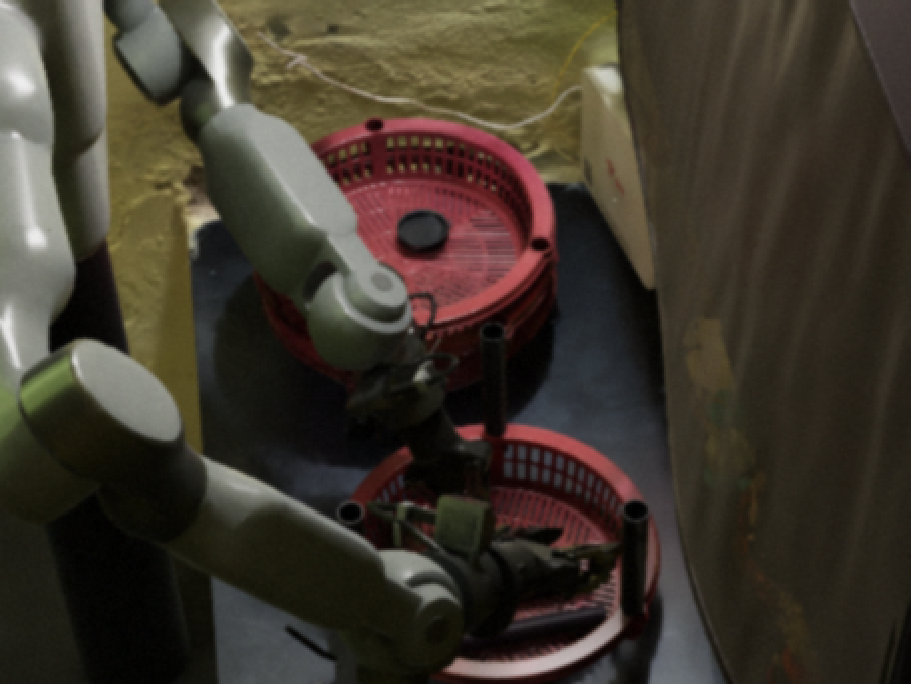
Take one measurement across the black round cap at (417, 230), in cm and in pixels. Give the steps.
Actual size ≈ 5.4 cm
Endpoints: (397, 230), (448, 230)
Apparent size = 448 − 397 = 51 px
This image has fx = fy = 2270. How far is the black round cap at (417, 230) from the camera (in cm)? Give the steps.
Depth = focal length × actual size / apparent size = 2270 × 5.4 / 51 = 240.4 cm
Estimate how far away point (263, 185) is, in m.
2.14
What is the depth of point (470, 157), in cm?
244.5
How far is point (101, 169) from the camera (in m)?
2.02
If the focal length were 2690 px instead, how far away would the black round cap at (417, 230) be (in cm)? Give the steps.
Depth = focal length × actual size / apparent size = 2690 × 5.4 / 51 = 284.8 cm
